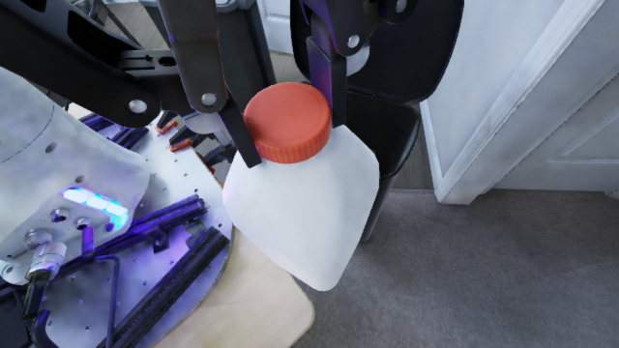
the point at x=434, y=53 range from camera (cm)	59.0
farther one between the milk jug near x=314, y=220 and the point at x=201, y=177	point at x=201, y=177
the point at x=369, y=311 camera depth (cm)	95.0
